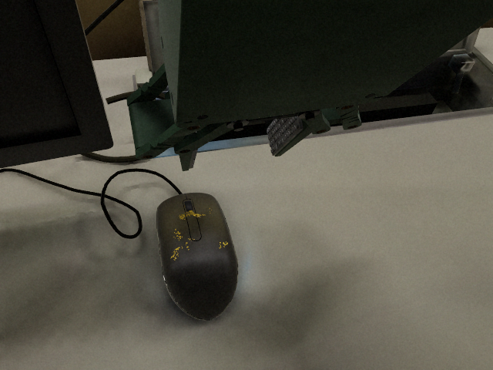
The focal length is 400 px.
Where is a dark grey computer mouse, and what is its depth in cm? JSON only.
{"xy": [204, 269], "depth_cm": 30.5}
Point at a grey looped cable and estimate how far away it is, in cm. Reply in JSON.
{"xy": [124, 158], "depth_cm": 40.6}
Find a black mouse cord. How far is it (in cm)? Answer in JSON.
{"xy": [105, 213], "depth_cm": 33.8}
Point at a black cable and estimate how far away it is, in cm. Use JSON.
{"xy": [98, 19], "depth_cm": 39.5}
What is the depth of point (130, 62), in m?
0.522
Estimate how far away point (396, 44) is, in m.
0.121
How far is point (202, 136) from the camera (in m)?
0.194
